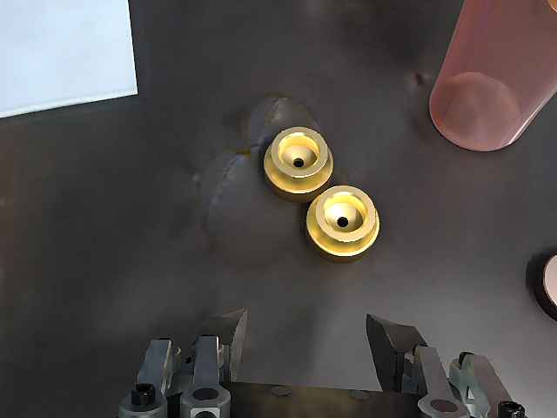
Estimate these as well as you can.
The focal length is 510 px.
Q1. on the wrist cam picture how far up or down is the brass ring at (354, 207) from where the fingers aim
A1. up: 1.6 inches

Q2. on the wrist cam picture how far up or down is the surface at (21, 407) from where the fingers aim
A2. down: 2.2 inches

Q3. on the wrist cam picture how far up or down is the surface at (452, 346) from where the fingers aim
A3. down: 1.2 inches

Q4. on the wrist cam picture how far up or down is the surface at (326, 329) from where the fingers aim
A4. down: 0.9 inches

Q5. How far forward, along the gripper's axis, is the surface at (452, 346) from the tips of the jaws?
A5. 1.7 inches

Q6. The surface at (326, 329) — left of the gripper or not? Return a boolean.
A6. false

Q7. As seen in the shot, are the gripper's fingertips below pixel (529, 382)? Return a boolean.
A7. false

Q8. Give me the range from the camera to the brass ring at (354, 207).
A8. 11.2 inches

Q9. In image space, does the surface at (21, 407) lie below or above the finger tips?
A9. below

